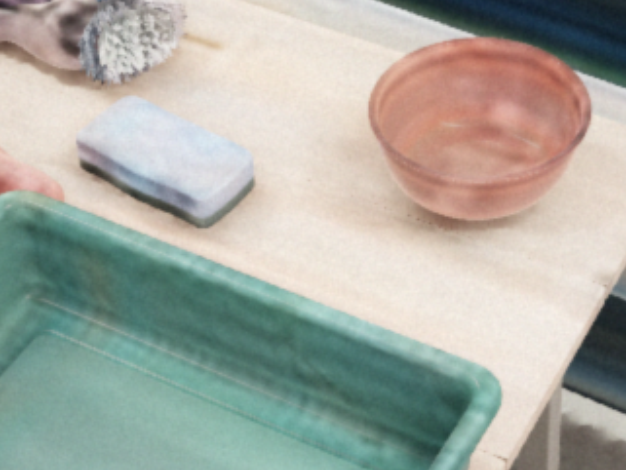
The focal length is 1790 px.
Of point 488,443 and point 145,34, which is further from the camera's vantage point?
point 145,34

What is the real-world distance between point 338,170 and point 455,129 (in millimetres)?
85

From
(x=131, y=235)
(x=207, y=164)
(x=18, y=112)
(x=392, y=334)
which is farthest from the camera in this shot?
(x=18, y=112)

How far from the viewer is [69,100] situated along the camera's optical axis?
1.24 meters

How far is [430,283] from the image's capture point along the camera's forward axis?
110.4 centimetres

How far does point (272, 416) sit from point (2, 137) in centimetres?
31.6

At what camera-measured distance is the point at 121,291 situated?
1.06m

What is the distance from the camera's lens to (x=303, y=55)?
1270mm

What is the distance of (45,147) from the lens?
1209 mm

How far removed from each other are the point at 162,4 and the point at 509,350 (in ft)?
1.20

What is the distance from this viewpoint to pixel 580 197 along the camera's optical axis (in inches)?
45.42

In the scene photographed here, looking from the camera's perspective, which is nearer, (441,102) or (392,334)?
(392,334)

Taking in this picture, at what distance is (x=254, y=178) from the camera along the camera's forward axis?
45.98 inches

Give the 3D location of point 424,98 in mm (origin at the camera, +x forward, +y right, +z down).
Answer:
(1186, 74, -91)

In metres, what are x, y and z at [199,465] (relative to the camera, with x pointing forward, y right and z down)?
(1.004, -0.063, 0.128)

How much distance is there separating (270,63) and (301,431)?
34.1 centimetres

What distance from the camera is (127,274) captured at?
105.1 cm

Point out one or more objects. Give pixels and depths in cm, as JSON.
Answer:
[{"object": "red bowl", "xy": [435, 137], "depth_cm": 119.1}, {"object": "sponge", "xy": [147, 156], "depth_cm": 115.8}, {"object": "green tray", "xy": [172, 457], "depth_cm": 100.9}]
